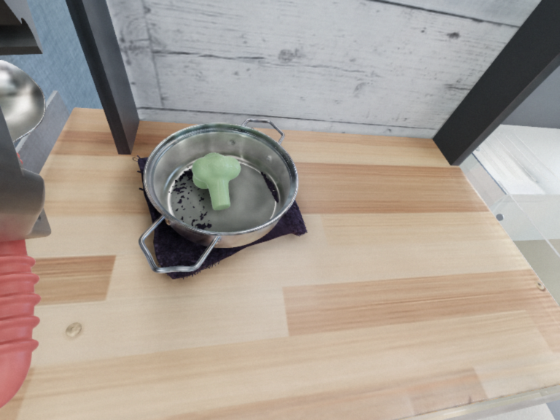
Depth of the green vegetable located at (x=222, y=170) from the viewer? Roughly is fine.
Somewhere near 18 cm.
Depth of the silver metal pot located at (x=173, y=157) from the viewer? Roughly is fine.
Somewhere near 19 cm.
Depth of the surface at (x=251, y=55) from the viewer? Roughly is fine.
Somewhere near 21 cm.
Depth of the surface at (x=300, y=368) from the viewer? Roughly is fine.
Somewhere near 15 cm.
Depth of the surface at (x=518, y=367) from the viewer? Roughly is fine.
Somewhere near 17 cm.
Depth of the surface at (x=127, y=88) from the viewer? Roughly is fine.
Somewhere near 21 cm.
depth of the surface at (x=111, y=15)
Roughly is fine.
The camera is 18 cm from the surface at (x=111, y=15).
